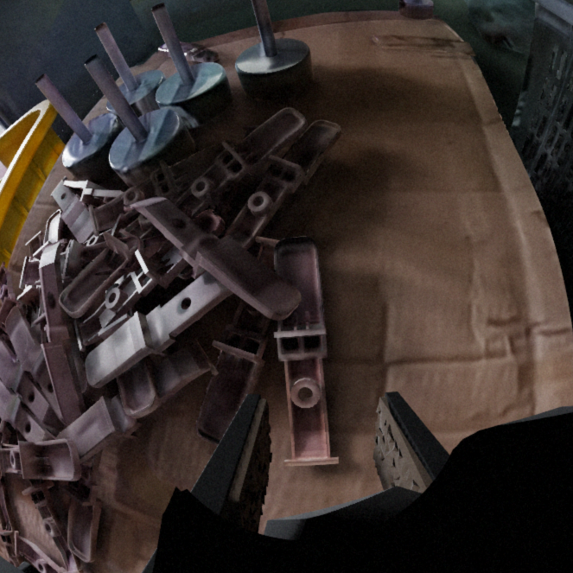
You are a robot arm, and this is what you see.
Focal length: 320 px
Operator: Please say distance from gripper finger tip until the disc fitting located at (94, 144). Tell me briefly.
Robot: 24.4 centimeters in a straight line.
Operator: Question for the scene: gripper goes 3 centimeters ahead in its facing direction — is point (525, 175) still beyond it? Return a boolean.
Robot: True
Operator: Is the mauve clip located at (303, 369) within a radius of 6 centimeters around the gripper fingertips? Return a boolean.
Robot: True
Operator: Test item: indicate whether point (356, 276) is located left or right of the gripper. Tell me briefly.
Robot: Right, no doubt.
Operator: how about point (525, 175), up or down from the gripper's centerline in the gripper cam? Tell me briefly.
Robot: It has to go up to point at point (525, 175).
